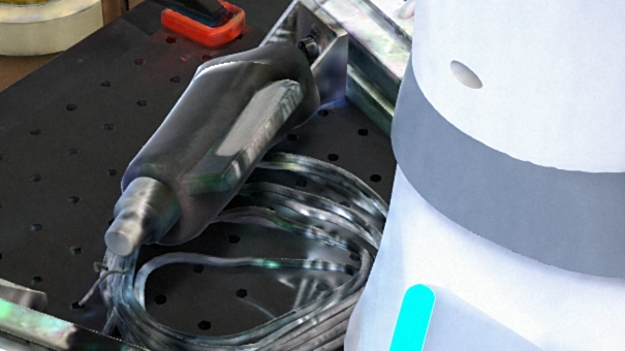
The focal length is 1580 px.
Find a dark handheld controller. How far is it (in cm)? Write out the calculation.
Position in the image: (192, 149)
Opposite edges: (168, 115), (242, 185)
Size in the image = √((242 − 168)² + (185 − 115)²) = 102 px
Actual size ≈ 4.5 cm
Depth = focal length × actual size / size in the image = 1580 × 4.5 / 102 = 69.7 cm
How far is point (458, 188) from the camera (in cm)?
49.5
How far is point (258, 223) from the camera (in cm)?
71.5
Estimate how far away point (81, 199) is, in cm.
73.5
